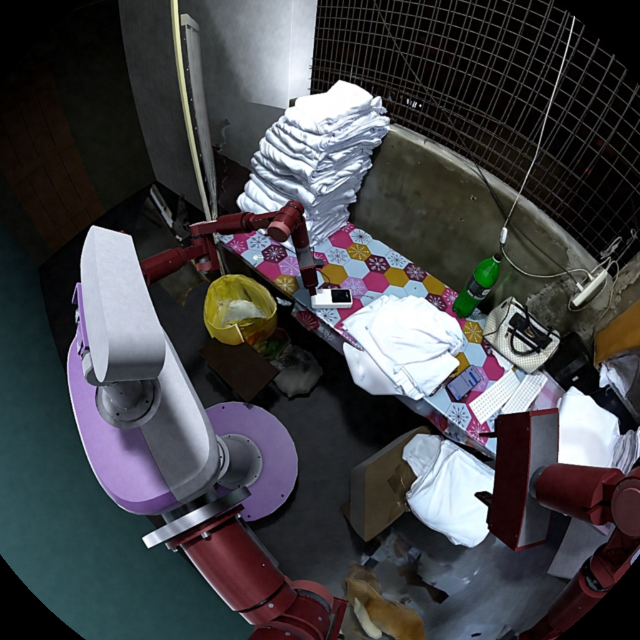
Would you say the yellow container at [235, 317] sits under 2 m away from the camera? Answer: yes
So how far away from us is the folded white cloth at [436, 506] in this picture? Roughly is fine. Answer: 0.73 m or so.
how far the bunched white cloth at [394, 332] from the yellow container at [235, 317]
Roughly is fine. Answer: Looks like 0.74 m.
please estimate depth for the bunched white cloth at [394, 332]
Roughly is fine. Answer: Depth: 0.85 m.
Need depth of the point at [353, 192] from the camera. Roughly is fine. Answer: About 1.01 m from the camera.
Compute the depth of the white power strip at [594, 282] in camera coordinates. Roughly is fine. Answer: Around 0.57 m.
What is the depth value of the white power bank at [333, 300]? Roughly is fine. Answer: Depth: 0.95 m.
